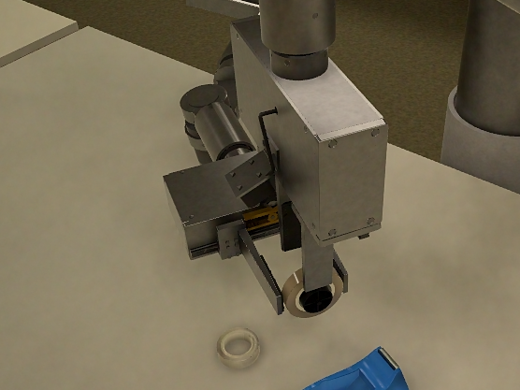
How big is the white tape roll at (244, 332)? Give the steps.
Real span ≈ 4.1 cm
Edge pixels: (217, 347), (260, 347)
Span in pixels = 260 - 217 = 43 px
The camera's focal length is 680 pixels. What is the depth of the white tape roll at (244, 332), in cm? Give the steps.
Depth = focal length · real span / span in pixels = 680 · 4.1 / 43 = 64.8 cm
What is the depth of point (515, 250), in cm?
76.2
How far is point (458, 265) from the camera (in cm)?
74.7
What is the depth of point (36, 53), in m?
1.156
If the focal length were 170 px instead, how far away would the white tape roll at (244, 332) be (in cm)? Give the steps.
Depth = focal length · real span / span in pixels = 170 · 4.1 / 43 = 16.2 cm
